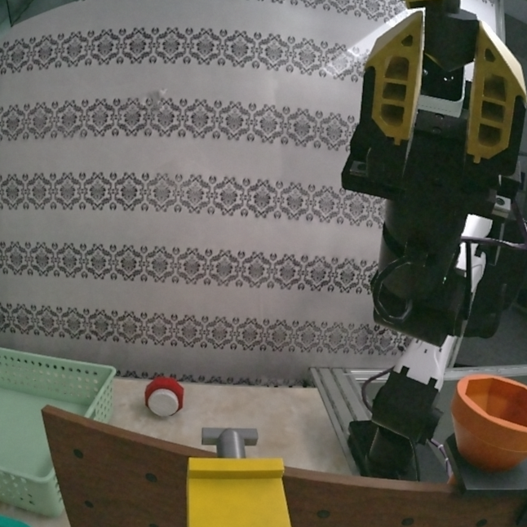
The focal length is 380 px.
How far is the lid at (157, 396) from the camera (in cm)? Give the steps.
True size ≈ 6.2 cm
Endpoints: (144, 395), (183, 398)
Size in the image = √((183 - 144)² + (398 - 395)²) = 39 px
Distance = focal length · true size / size in the image = 380 · 6.2 / 39 = 60.4 cm
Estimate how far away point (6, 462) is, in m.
0.442
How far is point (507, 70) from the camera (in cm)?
11.3
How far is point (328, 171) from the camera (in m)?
0.654
